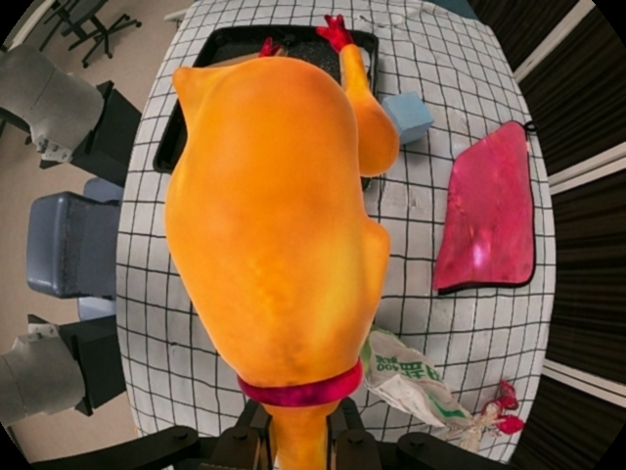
(1) How far is the pink cloth near (482, 214) beyond where the jaws currently end, along the gripper axis? Reply in plain English.
Solution: Approx. 18.2 centimeters.
(2) how about the pink cloth near (482, 214), up or down from the gripper axis in the gripper cam? Reply in plain English.
Solution: Shift up, then it points at the pink cloth near (482, 214).
(3) Determine whether the pink cloth near (482, 214) is positioned to the right of the gripper in the frame. Answer yes or no.
Solution: Yes
